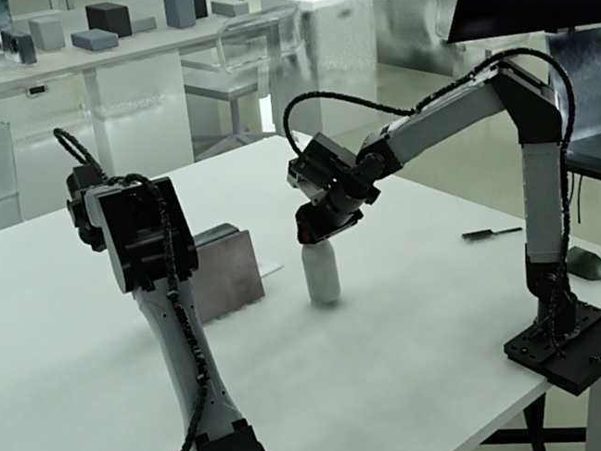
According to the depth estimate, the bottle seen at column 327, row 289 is 1.4 meters from the camera.
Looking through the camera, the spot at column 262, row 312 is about 1.5 meters away.
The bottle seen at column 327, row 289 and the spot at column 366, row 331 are 0.1 meters apart.
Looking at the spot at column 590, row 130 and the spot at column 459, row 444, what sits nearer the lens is the spot at column 459, row 444.
